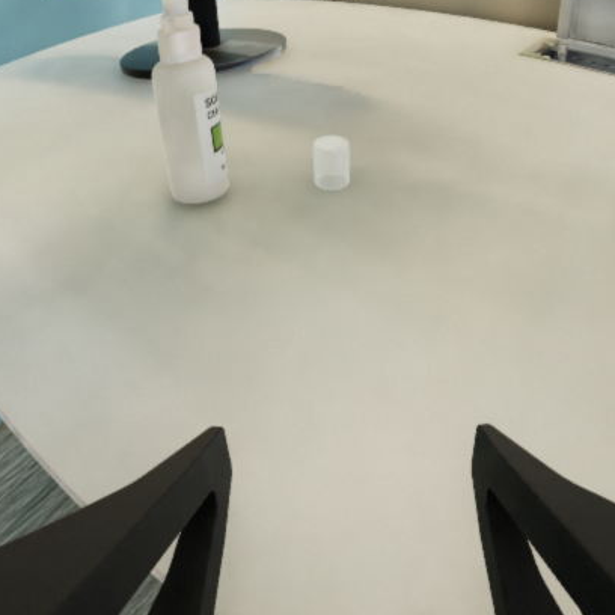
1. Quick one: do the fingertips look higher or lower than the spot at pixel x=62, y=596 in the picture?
higher
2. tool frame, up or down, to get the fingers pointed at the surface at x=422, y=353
down
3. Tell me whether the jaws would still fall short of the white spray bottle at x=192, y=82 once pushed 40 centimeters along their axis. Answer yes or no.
no
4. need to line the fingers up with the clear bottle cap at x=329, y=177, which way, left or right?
left
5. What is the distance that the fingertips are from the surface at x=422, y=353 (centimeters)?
10.0 centimeters
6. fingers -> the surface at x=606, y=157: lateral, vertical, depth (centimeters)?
18.6 centimeters right, then 1.2 centimeters up, then 26.8 centimeters forward
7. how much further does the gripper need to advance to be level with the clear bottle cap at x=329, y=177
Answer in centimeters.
21.6 centimeters
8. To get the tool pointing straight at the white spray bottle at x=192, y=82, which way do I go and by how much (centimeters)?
8.5 centimeters left, then 6.9 centimeters up
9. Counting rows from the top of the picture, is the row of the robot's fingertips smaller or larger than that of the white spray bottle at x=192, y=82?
larger
